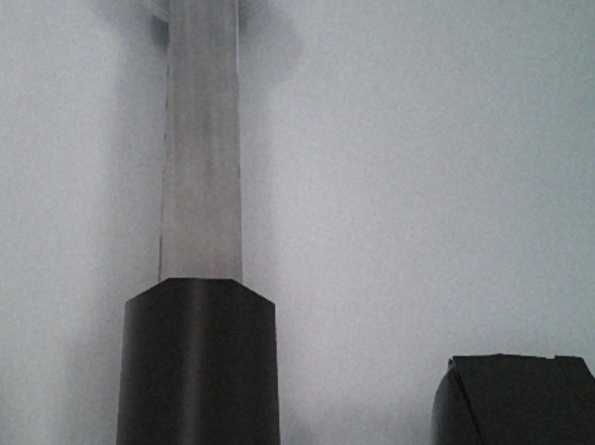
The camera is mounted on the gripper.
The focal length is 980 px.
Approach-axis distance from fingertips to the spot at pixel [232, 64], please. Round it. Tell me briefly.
Roughly 4 centimetres ahead of the tips.
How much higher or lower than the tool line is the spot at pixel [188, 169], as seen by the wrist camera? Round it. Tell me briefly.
That's 2 centimetres up, gripper frame.
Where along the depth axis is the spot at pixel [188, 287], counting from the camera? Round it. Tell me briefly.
Roughly 10 centimetres.
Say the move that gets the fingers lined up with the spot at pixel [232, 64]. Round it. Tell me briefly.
0 centimetres right and 3 centimetres up.
